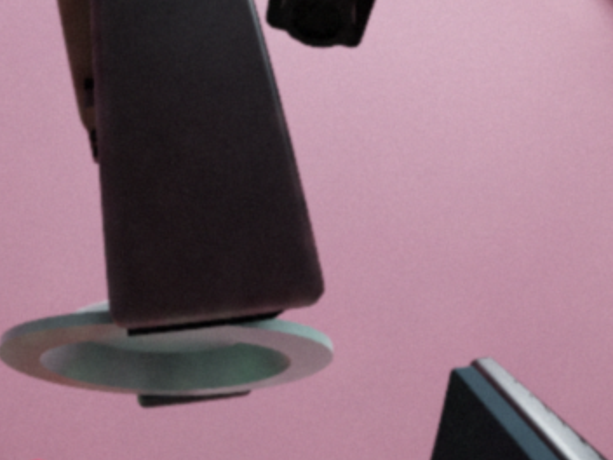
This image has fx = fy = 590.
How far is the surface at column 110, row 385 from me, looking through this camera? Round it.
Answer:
0.10 m
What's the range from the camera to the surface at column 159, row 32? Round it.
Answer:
0.07 m
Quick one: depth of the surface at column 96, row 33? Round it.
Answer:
0.07 m
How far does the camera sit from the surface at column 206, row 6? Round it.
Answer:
0.07 m
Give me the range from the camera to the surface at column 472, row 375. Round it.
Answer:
0.07 m
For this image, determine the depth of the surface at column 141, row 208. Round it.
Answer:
0.06 m
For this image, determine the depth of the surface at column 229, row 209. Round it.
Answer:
0.06 m
